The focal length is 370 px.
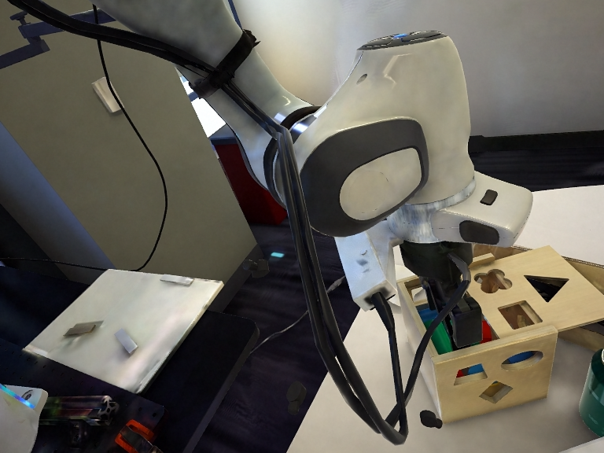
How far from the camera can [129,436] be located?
0.403m

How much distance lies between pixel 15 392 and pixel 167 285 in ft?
0.800

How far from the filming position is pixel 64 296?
732 millimetres

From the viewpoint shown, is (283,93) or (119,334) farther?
(119,334)

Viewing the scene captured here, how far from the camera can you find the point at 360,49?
286mm

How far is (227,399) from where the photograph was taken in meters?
1.479

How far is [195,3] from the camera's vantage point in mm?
257

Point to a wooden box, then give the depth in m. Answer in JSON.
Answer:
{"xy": [454, 400], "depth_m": 0.458}

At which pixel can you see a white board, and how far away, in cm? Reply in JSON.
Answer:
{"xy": [119, 304], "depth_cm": 64.2}

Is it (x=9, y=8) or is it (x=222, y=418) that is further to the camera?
(x=222, y=418)

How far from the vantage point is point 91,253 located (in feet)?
4.598

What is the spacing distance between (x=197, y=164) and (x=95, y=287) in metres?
1.067

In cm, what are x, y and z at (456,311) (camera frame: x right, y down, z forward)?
(15.3, 8.4, 36.4)

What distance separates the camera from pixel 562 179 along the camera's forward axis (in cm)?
192.4

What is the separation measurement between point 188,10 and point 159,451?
399 millimetres

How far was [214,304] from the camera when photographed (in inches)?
72.21

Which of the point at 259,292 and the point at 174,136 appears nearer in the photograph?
the point at 174,136

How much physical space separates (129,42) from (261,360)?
4.950 ft

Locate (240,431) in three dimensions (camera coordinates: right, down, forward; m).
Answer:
(-0.228, 0.756, 1.359)
